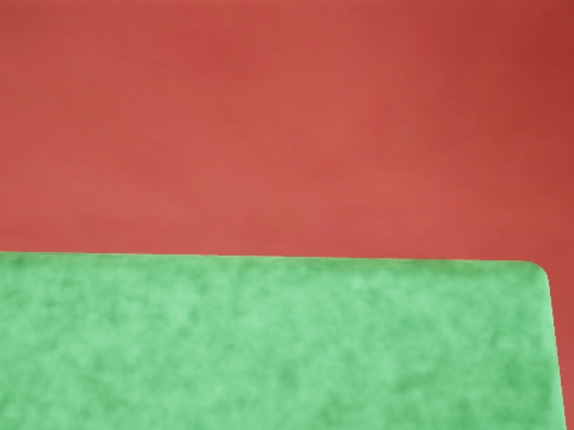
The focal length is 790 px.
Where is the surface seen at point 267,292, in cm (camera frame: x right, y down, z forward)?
(-0.2, 0.7, 7.6)

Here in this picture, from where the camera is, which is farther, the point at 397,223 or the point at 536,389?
the point at 397,223

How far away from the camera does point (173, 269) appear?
7.6 cm

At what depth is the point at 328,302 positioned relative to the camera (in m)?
0.075

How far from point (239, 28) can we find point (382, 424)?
9.3 cm

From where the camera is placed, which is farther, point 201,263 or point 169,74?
point 169,74

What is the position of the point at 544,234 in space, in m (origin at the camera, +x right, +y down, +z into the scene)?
(0.067, 0.005, 0.208)

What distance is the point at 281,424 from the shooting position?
7.1cm

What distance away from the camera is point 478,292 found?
0.076 metres

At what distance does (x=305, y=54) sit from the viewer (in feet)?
0.498

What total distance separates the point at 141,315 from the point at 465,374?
0.100 ft

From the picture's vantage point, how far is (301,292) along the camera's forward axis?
0.248 ft

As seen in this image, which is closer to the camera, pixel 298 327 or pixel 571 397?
pixel 298 327

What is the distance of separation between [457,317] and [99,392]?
3.4 cm

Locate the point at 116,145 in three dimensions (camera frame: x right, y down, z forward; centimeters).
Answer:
(-3.8, -1.6, 17.6)

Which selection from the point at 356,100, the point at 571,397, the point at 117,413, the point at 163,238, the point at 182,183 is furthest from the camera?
the point at 571,397

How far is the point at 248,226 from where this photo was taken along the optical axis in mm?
205

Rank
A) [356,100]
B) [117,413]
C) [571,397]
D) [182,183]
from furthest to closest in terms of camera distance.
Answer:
[571,397] → [182,183] → [356,100] → [117,413]

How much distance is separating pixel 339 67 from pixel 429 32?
0.019 m

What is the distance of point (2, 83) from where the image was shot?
0.519 ft

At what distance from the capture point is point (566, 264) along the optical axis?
221 millimetres
